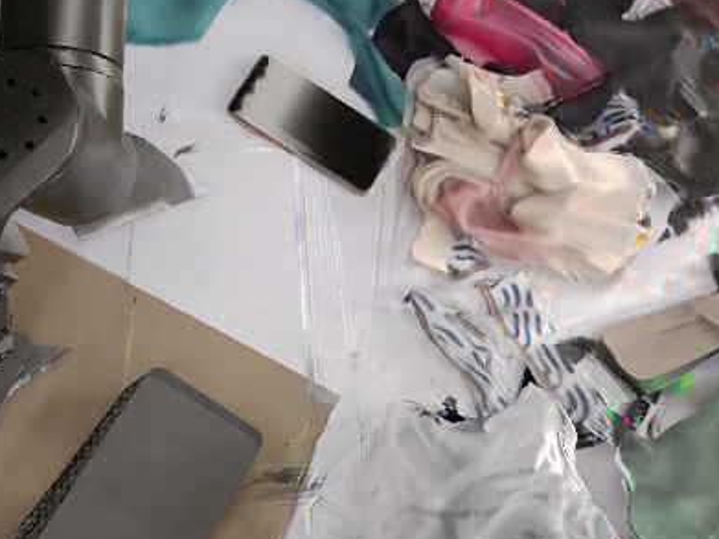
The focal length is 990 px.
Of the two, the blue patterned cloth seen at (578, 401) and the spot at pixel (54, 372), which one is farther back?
blue patterned cloth seen at (578, 401)
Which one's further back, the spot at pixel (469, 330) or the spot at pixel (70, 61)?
spot at pixel (469, 330)
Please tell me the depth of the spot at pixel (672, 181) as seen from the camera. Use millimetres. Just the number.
1065
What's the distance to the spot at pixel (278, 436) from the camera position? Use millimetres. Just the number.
899
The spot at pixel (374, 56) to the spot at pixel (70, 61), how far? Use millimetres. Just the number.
527
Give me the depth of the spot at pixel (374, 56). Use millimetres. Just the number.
1041
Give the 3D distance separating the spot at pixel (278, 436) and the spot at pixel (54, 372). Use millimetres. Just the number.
205
